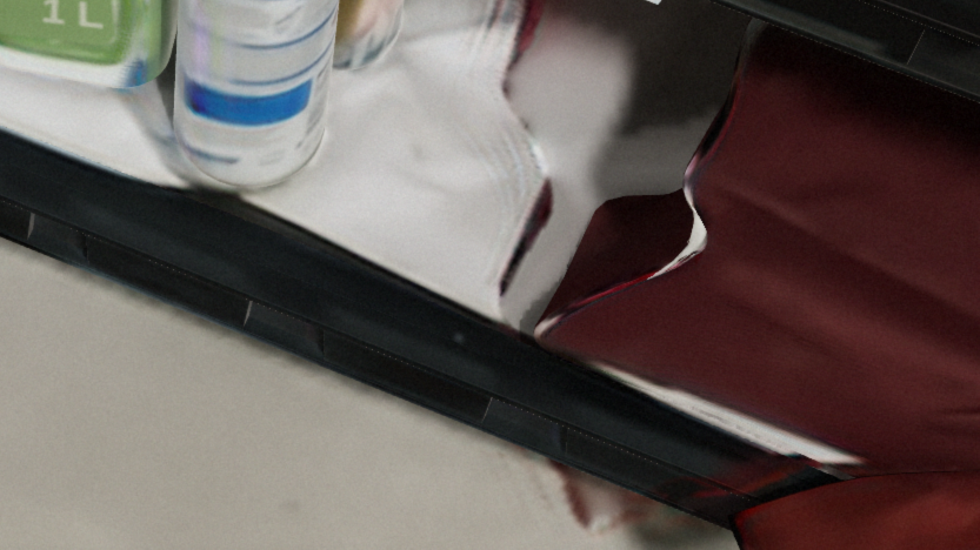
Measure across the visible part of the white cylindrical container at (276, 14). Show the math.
True span ≈ 5.9 cm
Endpoints: (179, 4), (336, 21)
Span in the image = √((336 − 179)² + (21 − 4)²) = 158 px
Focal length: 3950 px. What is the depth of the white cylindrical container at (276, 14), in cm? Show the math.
Distance = focal length × true span ÷ span in the image = 3950 × 5.9 ÷ 158 = 147.5 cm
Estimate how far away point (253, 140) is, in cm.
151.7
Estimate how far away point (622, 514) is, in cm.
164.6
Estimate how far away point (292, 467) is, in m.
1.647
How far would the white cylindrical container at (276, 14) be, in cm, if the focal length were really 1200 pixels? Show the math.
Distance = focal length × true span ÷ span in the image = 1200 × 5.9 ÷ 158 = 44.8 cm
